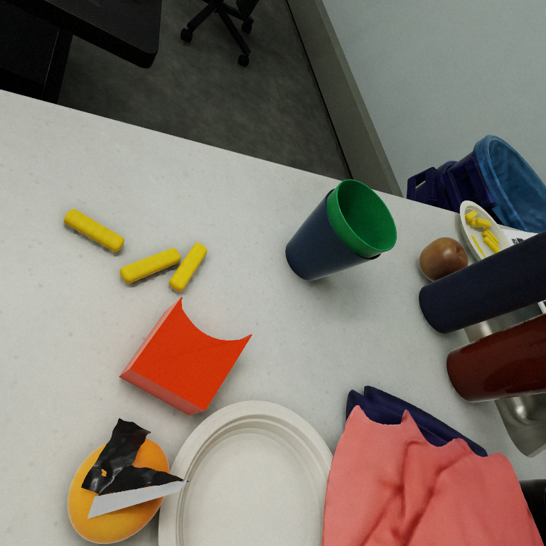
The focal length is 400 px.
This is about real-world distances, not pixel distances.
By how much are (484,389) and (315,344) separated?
0.239m

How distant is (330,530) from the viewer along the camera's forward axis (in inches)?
11.63

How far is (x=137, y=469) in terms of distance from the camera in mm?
217

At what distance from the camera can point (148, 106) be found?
1643 millimetres

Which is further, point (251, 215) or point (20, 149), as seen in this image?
point (251, 215)

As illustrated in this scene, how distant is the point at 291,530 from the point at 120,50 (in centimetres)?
56.0

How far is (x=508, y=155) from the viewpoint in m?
1.474

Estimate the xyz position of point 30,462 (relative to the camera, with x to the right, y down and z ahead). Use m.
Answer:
(-0.140, 0.109, 0.229)

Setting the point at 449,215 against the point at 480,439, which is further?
the point at 449,215

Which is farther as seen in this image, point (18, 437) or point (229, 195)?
point (229, 195)

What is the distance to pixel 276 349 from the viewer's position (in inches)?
14.56

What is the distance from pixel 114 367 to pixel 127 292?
59mm

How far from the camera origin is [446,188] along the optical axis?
4.128 ft

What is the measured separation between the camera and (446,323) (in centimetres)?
52.5

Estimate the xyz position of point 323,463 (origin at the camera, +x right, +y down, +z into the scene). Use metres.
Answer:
(0.041, 0.155, 0.323)

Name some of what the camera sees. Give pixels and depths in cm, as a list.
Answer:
- yellow toy fry (188, 273): 33.6 cm
- green cup (360, 221): 42.2 cm
- red tumbler (501, 370): 46.0 cm
- dark blue bottle (520, 282): 45.1 cm

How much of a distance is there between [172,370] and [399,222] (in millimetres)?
459

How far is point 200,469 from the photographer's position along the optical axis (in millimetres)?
281
